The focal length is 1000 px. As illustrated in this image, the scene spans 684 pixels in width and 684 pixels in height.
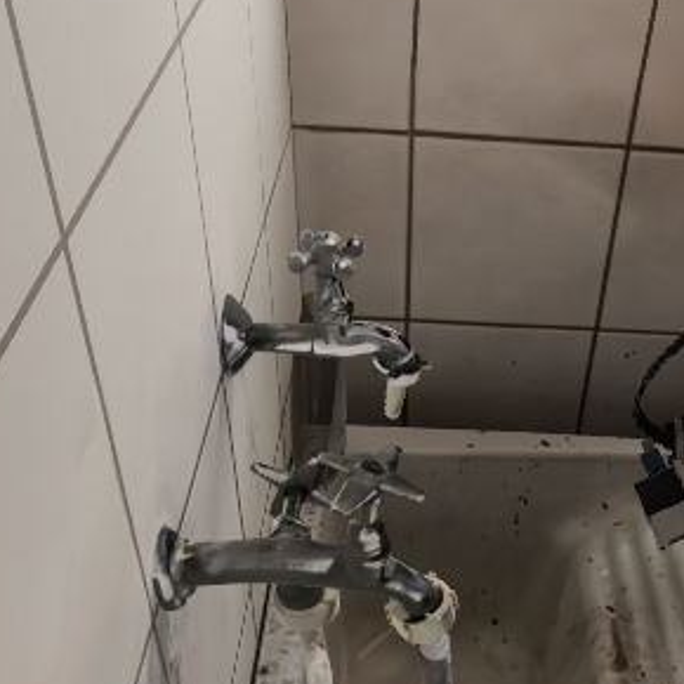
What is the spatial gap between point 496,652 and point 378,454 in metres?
0.748

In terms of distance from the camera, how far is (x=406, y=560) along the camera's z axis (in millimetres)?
1082

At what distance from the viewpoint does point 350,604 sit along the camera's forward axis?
3.562 feet

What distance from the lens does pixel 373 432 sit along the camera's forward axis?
104.2 cm

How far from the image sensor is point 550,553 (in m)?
1.071

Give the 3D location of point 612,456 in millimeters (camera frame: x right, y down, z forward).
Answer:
(282, 119, 1013)

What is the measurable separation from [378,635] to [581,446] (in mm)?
329

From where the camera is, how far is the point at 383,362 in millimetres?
664

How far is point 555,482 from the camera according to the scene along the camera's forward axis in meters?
1.028

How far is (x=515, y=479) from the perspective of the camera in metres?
1.027

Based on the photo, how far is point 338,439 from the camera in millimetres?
950

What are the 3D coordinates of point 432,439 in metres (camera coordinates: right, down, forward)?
(0.094, 0.103, 1.033)
